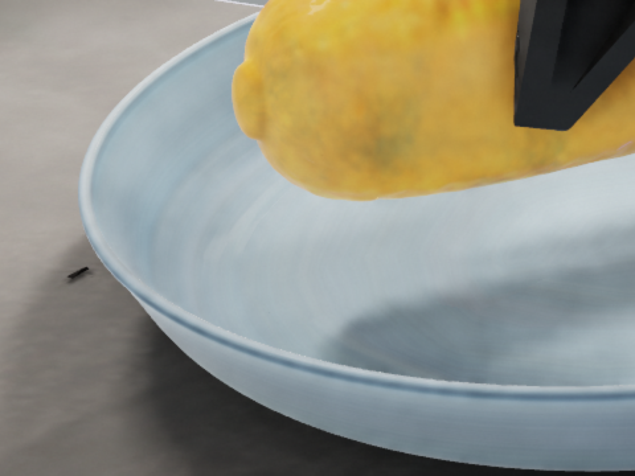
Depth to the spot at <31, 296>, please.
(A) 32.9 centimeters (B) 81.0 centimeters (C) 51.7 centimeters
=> (C)
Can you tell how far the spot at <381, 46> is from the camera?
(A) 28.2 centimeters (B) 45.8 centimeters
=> (B)
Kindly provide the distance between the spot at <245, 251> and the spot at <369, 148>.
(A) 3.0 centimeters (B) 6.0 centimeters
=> (B)
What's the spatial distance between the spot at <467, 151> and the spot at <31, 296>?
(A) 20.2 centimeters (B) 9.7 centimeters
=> (B)
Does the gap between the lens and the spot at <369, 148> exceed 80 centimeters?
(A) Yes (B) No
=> (B)
